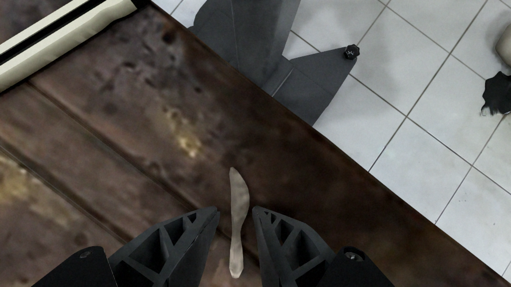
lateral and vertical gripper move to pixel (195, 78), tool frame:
26 millimetres to the left; 84 millimetres up
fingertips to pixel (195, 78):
91 millimetres
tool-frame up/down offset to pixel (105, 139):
45 millimetres up
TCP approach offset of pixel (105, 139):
13 millimetres
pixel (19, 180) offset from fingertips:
134 millimetres to the left; 20 millimetres up; 8 millimetres forward
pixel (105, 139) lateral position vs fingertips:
84 millimetres to the left
